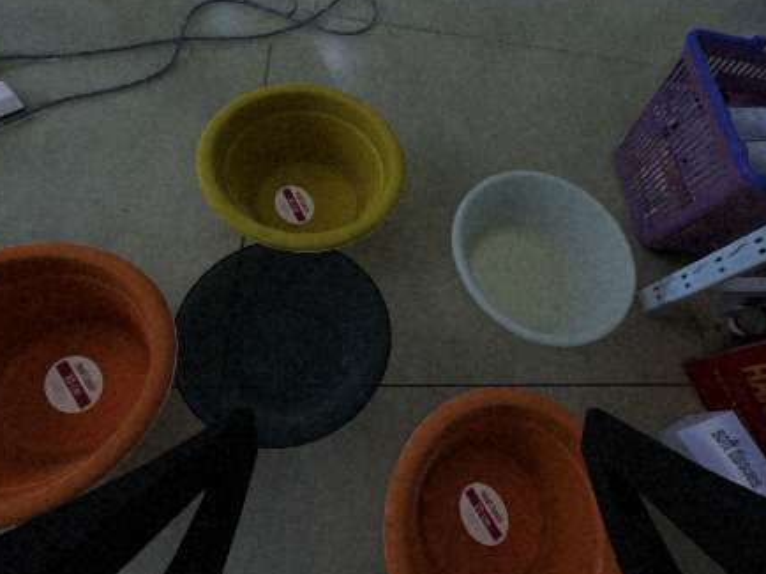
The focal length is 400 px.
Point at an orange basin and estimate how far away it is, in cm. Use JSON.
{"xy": [18, 412], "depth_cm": 50.0}
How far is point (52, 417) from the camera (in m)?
0.504
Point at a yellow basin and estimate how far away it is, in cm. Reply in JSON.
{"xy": [269, 145], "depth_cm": 68.0}
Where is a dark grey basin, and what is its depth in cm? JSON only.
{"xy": [277, 338], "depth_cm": 59.2}
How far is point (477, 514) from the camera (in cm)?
54.3
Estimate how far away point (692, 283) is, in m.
0.632
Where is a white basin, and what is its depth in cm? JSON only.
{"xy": [562, 267], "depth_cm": 72.6}
